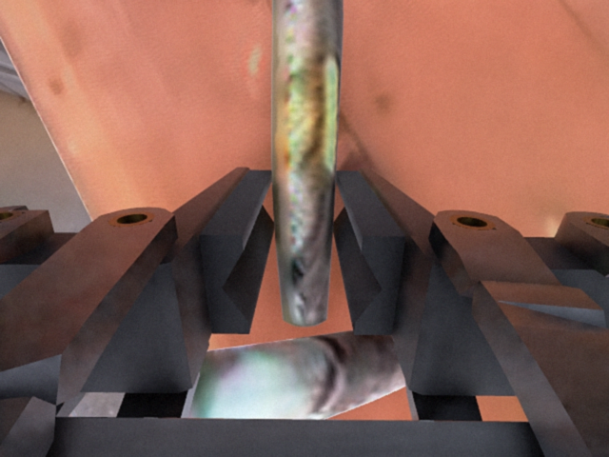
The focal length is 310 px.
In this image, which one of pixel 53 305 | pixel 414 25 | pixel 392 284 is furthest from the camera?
pixel 414 25

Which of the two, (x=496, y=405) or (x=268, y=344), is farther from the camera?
(x=496, y=405)

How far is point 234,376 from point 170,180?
97 millimetres

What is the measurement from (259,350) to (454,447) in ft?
0.232

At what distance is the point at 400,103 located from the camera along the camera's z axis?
14.7 centimetres

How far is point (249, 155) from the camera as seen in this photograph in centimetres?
14.4

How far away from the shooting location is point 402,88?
0.487 ft

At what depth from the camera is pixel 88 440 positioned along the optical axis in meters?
0.021

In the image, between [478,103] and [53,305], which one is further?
[478,103]

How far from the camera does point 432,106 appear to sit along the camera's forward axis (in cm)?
14.7

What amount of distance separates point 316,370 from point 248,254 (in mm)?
35

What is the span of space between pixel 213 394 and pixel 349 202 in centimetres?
5.6

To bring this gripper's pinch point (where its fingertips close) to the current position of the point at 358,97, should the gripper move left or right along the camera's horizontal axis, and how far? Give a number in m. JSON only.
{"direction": "right", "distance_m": 0.025}

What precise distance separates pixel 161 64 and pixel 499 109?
0.161m

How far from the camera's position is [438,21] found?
0.153m

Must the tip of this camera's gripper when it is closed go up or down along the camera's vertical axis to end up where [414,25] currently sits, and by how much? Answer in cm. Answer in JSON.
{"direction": "up", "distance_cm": 9.0}

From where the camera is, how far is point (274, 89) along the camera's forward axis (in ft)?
0.324

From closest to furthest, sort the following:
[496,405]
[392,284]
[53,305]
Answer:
[53,305] < [392,284] < [496,405]

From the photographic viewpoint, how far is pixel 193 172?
0.142 m

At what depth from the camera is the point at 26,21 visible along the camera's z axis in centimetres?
15.1

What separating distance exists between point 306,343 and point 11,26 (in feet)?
0.661

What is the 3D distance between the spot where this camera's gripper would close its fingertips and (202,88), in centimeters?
8.5

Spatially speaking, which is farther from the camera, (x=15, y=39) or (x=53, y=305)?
(x=15, y=39)

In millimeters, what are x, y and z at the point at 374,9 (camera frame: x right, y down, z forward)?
(34, -107, 153)

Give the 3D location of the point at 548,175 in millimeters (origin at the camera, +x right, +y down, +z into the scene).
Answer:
(112, -24, 144)

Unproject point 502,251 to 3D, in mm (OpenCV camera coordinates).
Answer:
(24, 3, 37)

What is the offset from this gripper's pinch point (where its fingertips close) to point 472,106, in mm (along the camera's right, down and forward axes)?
(79, -49, 41)
